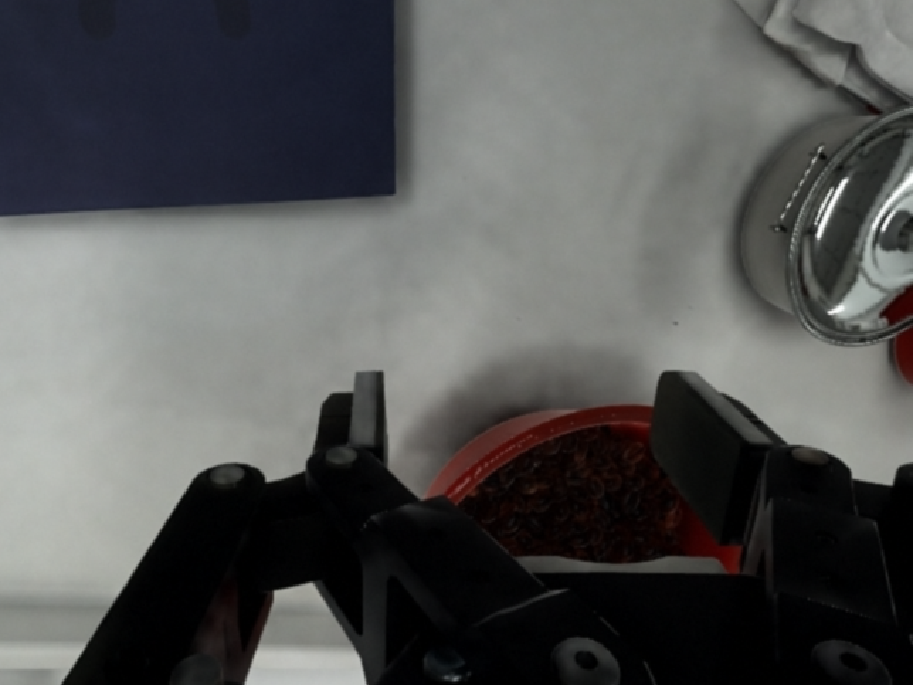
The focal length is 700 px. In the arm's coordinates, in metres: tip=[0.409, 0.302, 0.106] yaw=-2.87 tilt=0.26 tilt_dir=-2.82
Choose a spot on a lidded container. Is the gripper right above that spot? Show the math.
Lidded container: pixel (776, 214)
Going straight down, the gripper lands at: (381, 272)
Gap right in the image ~ 0.162 m
Gap up in the image ~ 0.020 m
Image right, in the arm's axes = (cos(yaw), sin(yaw)) = (cos(-2.87), sin(-2.87)) = (-0.963, -0.268)
Image up, in the arm's axes = (-sin(yaw), cos(yaw)) = (0.268, -0.963)
Move = gap right * image right + gap up * image up = 0.162 * (-0.963, -0.268) + 0.020 * (0.268, -0.963) = (-0.151, -0.063) m
Goal = tip + move = (0.409, 0.302) + (-0.151, -0.063) = (0.258, 0.239) m
Distance to move = sqrt((-0.151)**2 + (-0.063)**2) = 0.164 m
Lined up (within 0.02 m)? 0.164 >= 0.02, so no
